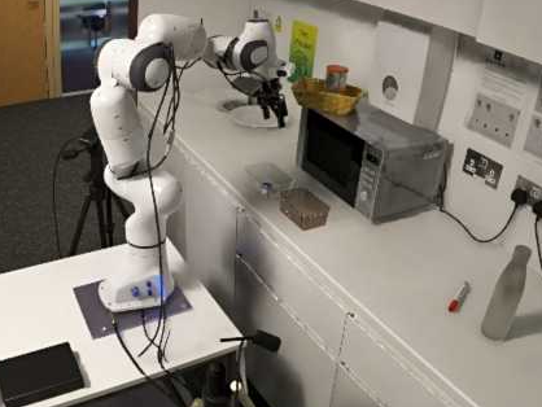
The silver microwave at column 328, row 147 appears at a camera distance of 5.6 feet.
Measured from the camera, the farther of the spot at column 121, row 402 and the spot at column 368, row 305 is the spot at column 121, row 402.
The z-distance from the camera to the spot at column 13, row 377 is 3.8 feet.
